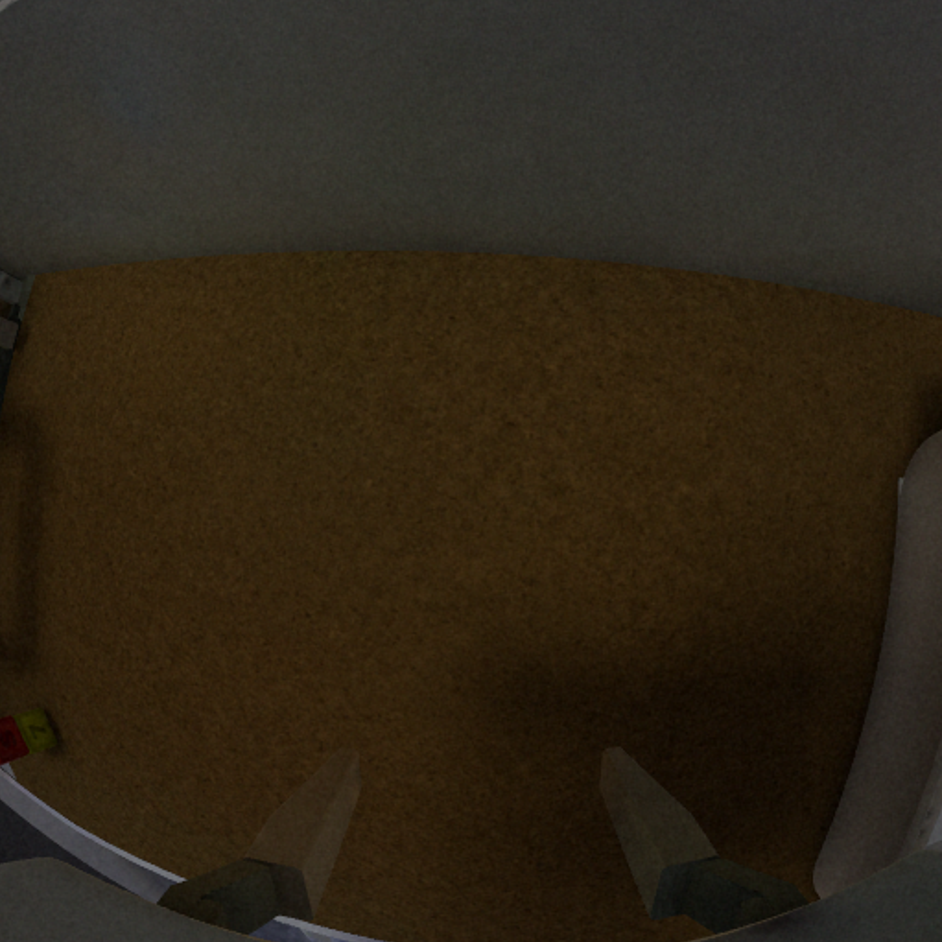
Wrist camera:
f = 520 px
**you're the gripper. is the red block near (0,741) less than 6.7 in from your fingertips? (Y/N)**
N

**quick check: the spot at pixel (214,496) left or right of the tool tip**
left

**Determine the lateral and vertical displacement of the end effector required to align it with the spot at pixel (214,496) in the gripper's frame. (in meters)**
0.163 m left, 0.083 m up

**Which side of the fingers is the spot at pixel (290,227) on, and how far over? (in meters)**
0.113 m left

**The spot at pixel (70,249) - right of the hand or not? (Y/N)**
N

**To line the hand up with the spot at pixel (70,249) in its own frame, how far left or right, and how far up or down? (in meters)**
0.321 m left, 0.264 m up

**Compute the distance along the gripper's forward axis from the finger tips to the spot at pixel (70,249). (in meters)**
0.133 m

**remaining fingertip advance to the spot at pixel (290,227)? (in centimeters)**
11.4 cm

